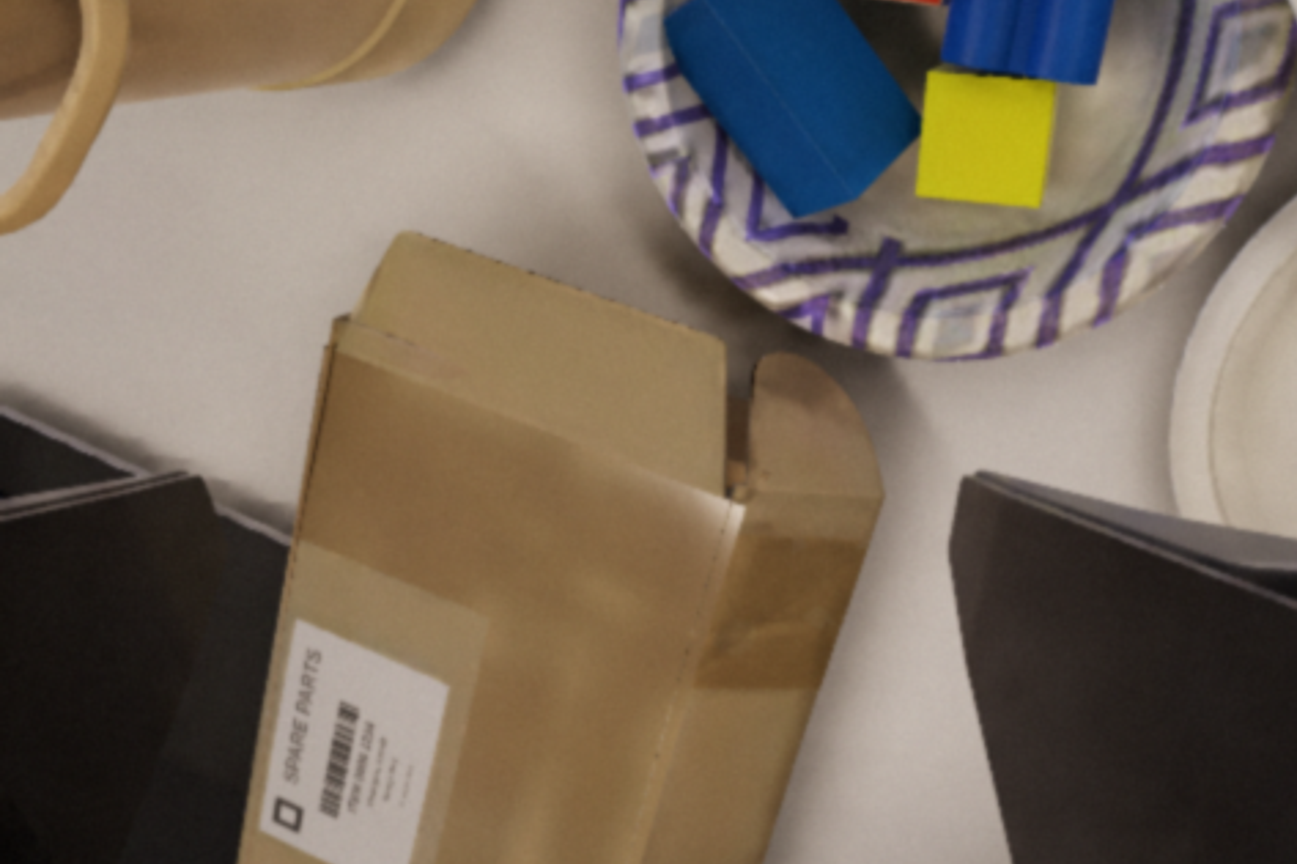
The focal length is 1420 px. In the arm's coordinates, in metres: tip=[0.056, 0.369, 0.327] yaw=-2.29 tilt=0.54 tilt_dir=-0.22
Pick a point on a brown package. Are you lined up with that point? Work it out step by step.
Brown package: pixel (621, 711)
Spot straight below the gripper: (919, 170)
Gap right in the image ≈ -0.066 m
Gap up in the image ≈ -0.140 m
Image right, in the arm's axes = (cos(yaw), sin(yaw)) = (cos(-2.29), sin(-2.29)) = (-0.659, -0.752)
Image up, in the arm's axes = (-sin(yaw), cos(yaw)) = (0.752, -0.659)
Move = gap right × image right + gap up × image up = -0.066 × (-0.659, -0.752) + (-0.140) × (0.752, -0.659) = (-0.062, 0.142) m
Goal = tip + move = (0.056, 0.369) + (-0.062, 0.142) = (-0.006, 0.511) m
Distance to move = √((-0.062)² + 0.142²) = 0.155 m
Lined up (within 0.02 m)? 0.155 ≥ 0.02, so no
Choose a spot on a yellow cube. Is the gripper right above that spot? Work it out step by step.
Yellow cube: pixel (991, 122)
Spot straight below the gripper: (919, 170)
Gap right in the image ≈ 0.021 m
Gap up in the image ≈ 0.016 m
Image right, in the arm's axes = (cos(yaw), sin(yaw)) = (cos(-2.29), sin(-2.29)) = (-0.659, -0.752)
Image up, in the arm's axes = (-sin(yaw), cos(yaw)) = (0.752, -0.659)
Move = gap right × image right + gap up × image up = 0.021 × (-0.659, -0.752) + 0.016 × (0.752, -0.659) = (-0.002, -0.026) m
Goal = tip + move = (0.056, 0.369) + (-0.002, -0.026) = (0.054, 0.343) m
Distance to move = √((-0.002)² + (-0.026)²) = 0.026 m
Lined up (within 0.02 m)? 0.026 ≥ 0.02, so no
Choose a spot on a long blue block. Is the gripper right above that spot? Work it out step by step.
Long blue block: pixel (804, 89)
Spot straight below the gripper: (919, 170)
Gap right in the image ≈ -0.021 m
Gap up in the image ≈ 0.023 m
Image right, in the arm's axes = (cos(yaw), sin(yaw)) = (cos(-2.29), sin(-2.29)) = (-0.659, -0.752)
Image up, in the arm's axes = (-sin(yaw), cos(yaw)) = (0.752, -0.659)
Move = gap right × image right + gap up × image up = -0.021 × (-0.659, -0.752) + 0.023 × (0.752, -0.659) = (0.031, 0.001) m
Goal = tip + move = (0.056, 0.369) + (0.031, 0.001) = (0.087, 0.370) m
Distance to move = √(0.031² + 0.001²) = 0.031 m
Lined up (within 0.02 m)? 0.031 ≥ 0.02, so no
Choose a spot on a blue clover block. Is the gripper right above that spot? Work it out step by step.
Blue clover block: pixel (1029, 20)
Spot straight below the gripper: (919, 170)
Gap right in the image ≈ 0.027 m
Gap up in the image ≈ 0.039 m
Image right, in the arm's axes = (cos(yaw), sin(yaw)) = (cos(-2.29), sin(-2.29)) = (-0.659, -0.752)
Image up, in the arm's axes = (-sin(yaw), cos(yaw)) = (0.752, -0.659)
Move = gap right × image right + gap up × image up = 0.027 × (-0.659, -0.752) + 0.039 × (0.752, -0.659) = (0.012, -0.046) m
Goal = tip + move = (0.056, 0.369) + (0.012, -0.046) = (0.068, 0.323) m
Distance to move = √(0.012² + (-0.046)²) = 0.048 m
Lined up (within 0.02 m)? 0.048 ≥ 0.02, so no
